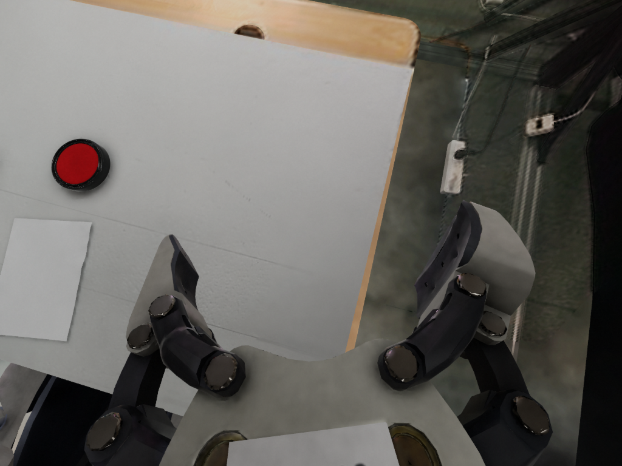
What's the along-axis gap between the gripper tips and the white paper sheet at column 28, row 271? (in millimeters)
Looks like 82 millimeters.
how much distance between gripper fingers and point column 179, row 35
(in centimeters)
39.6 centimeters from the fingertips.
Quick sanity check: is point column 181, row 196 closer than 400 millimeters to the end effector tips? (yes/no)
yes
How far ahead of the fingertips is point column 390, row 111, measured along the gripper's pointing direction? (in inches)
I'd say 9.3 inches.
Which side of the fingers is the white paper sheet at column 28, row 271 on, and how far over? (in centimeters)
Close to 35.5 centimeters left.
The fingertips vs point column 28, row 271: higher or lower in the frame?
In the frame, the fingertips appear higher than point column 28, row 271.
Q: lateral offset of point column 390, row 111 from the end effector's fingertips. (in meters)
For point column 390, row 111: 0.115 meters right.
